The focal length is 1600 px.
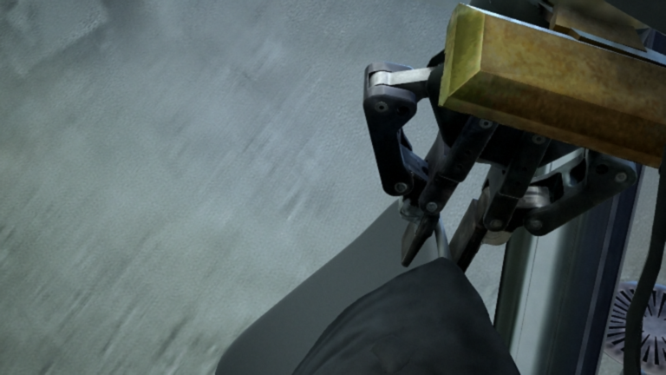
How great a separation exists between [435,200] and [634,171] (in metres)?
0.091

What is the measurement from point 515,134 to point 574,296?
0.606 m

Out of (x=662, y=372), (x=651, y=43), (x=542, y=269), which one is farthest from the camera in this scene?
(x=662, y=372)

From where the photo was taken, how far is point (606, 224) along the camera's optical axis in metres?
1.250

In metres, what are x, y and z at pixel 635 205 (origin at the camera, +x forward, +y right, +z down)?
(1.302, 0.246, 0.014)

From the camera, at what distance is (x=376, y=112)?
70.6 centimetres

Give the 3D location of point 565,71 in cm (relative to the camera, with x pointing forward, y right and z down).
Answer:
(60.0, 8.7, -4.3)

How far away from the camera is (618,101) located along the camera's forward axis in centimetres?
60.0

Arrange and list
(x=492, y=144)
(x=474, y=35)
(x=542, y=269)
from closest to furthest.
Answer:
(x=474, y=35)
(x=492, y=144)
(x=542, y=269)

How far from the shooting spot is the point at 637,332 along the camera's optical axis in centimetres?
49.4

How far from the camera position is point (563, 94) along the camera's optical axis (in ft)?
1.950

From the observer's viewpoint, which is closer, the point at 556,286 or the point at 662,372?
the point at 556,286

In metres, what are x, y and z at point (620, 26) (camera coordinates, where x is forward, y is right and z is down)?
(0.634, 0.114, -0.064)

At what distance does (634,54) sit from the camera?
0.615m

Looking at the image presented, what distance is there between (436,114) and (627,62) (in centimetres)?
12.2

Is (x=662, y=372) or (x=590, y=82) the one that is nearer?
(x=590, y=82)

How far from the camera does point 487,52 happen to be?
59.2 centimetres

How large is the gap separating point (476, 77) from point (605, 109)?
0.168 feet

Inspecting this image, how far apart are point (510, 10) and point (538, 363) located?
73.3 centimetres

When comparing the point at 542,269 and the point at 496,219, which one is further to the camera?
the point at 542,269

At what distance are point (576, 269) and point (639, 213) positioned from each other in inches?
57.80

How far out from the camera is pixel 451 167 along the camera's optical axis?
72.1 centimetres

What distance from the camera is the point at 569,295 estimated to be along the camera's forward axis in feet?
4.269
